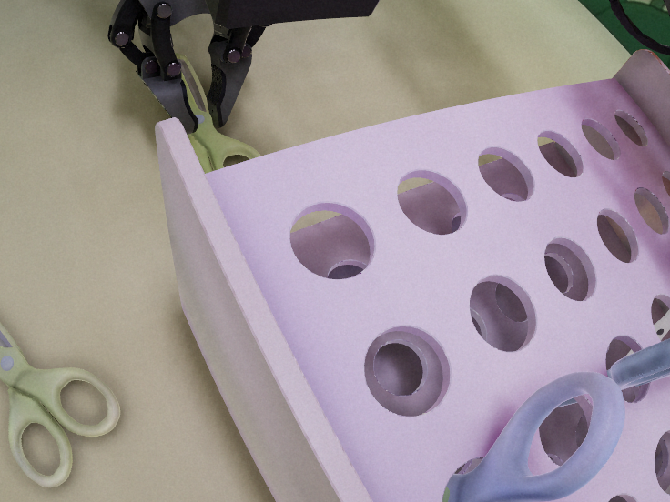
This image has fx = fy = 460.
Looking through the camera, the green scissors at (25, 389) is about 18.0 centimeters away.
The distance from the camera to the surface at (186, 4) is 20.9 centimeters.
A string stretched from the green scissors at (25, 389) to the surface at (568, 397) would measure 22.6 centimeters.
distance from the surface at (356, 440) to the surface at (387, 411) is roughly 1.2 centimeters
